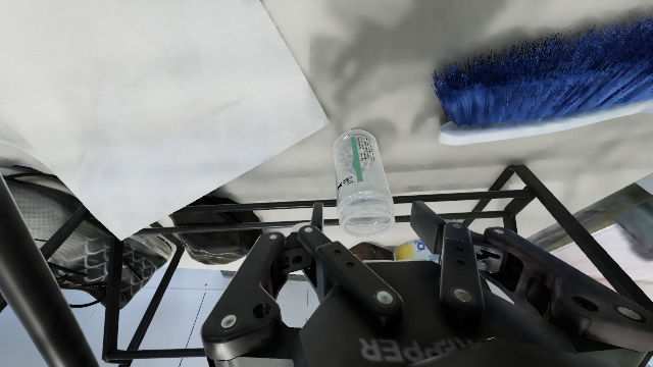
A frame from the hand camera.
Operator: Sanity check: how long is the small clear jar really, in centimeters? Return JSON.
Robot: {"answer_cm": 10.6}
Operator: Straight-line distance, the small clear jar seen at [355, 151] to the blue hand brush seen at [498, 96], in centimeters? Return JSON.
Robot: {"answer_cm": 11.3}
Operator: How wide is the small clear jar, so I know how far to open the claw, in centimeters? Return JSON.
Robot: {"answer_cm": 4.4}
